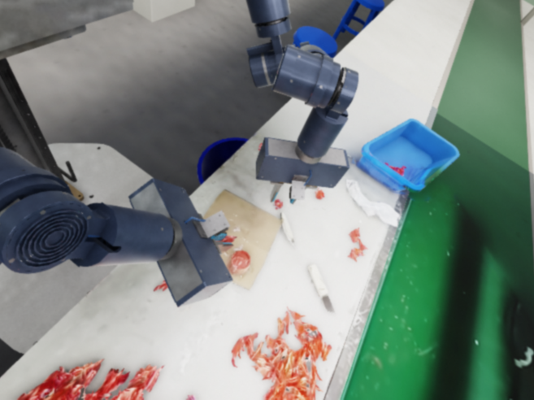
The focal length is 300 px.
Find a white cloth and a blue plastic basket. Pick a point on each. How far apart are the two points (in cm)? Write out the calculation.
White cloth: at (358, 197), depth ≈ 77.0 cm
Blue plastic basket: at (403, 140), depth ≈ 98.1 cm
Gap across the image ≈ 25.0 cm
Depth gap = 98.1 - 77.0 = 21.1 cm
Total distance = √(gap across the image² + depth gap²) = √(25.0² + 21.1²) = 32.7 cm
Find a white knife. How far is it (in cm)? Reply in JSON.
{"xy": [314, 272], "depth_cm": 61.8}
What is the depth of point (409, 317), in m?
0.652
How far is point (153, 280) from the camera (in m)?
0.524
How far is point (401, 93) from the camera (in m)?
1.155
